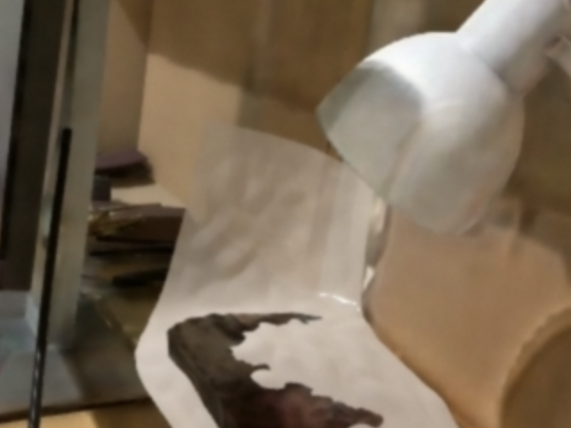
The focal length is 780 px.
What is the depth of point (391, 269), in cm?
73.4
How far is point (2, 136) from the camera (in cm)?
38.6
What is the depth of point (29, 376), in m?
0.622
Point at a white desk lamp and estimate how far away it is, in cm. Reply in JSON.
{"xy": [451, 149], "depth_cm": 40.7}
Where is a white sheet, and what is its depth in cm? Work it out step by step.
Location: (264, 291)
Opposite edges: (136, 350), (363, 267)
Size in pixels = √((363 − 136)² + (350 − 267)²) = 242 px
Real size ≈ 23.8 cm
Depth = focal length × real size / size in pixels = 780 × 23.8 / 242 = 76.7 cm
